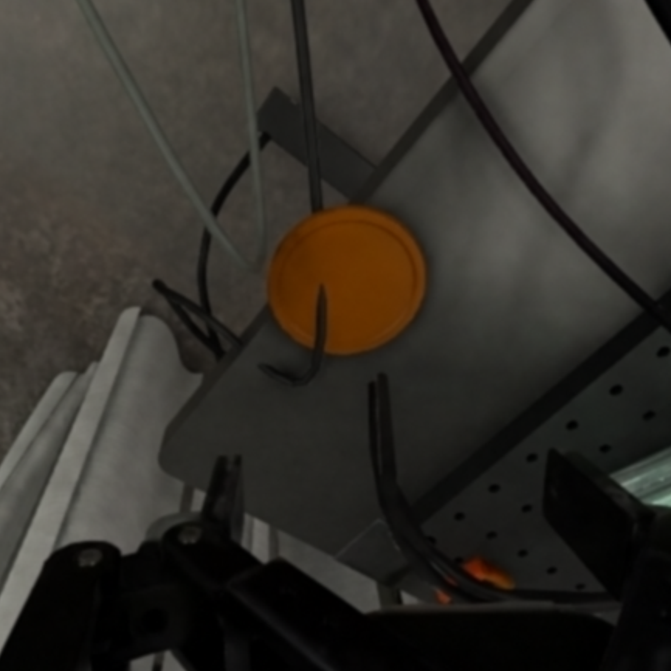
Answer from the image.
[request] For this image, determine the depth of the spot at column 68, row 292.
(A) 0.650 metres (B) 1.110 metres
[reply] (B)
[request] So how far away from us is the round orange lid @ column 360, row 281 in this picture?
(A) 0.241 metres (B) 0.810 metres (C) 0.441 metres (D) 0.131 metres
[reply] (A)
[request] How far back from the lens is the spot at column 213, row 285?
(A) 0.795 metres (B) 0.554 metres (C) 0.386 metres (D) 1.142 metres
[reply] (D)
